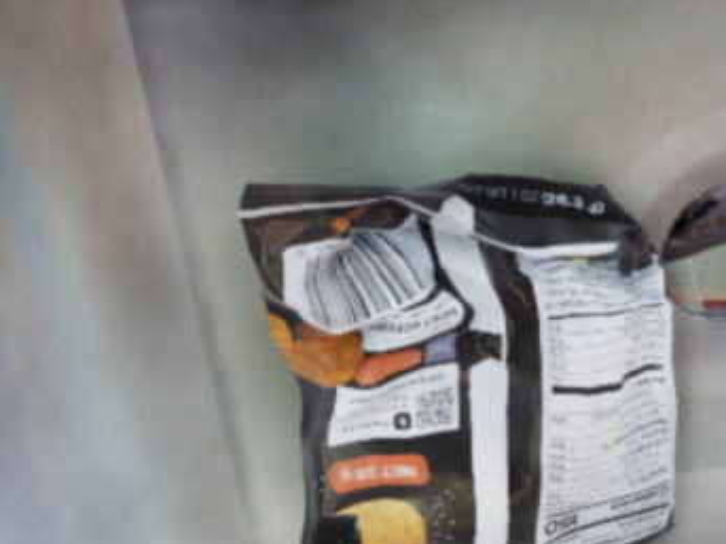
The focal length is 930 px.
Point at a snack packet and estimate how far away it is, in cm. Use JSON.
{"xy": [460, 407], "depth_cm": 24.9}
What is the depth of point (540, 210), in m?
0.24
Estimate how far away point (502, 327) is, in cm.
24.3
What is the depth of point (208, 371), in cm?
27.2
